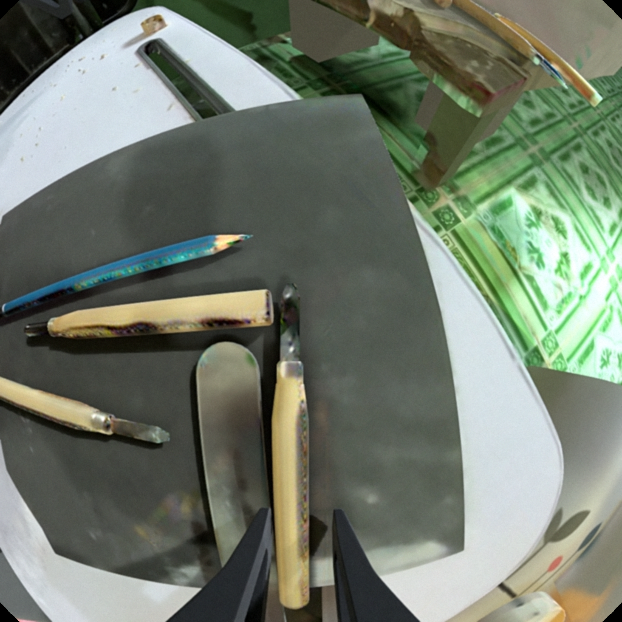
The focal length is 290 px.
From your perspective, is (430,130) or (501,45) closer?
(501,45)

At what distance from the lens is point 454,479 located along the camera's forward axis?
97mm

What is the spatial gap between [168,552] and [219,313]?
11.5cm

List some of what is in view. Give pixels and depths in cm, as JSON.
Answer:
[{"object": "grey flat bar", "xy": [240, 373], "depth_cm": 10.1}, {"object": "blue pencil", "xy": [123, 271], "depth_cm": 10.5}, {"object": "tan chisel", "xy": [289, 549], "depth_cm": 8.2}]

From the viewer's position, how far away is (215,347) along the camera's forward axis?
10.2 cm

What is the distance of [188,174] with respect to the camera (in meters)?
0.12

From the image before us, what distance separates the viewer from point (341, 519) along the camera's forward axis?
0.262ft

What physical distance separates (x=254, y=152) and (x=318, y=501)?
152 millimetres

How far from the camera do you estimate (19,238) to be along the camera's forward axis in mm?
118

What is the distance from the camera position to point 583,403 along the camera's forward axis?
0.521 feet

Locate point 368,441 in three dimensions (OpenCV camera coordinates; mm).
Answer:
(21, 49, 101)

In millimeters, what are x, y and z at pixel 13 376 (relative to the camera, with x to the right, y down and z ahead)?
(-174, 38, 105)

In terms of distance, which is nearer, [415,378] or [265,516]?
[265,516]

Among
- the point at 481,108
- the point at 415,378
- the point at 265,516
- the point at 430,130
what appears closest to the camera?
the point at 265,516

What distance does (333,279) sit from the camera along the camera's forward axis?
0.11 meters

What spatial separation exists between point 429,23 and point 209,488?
1.019 feet

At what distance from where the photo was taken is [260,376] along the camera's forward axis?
0.11 metres

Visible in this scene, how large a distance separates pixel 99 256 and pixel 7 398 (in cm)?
9.6
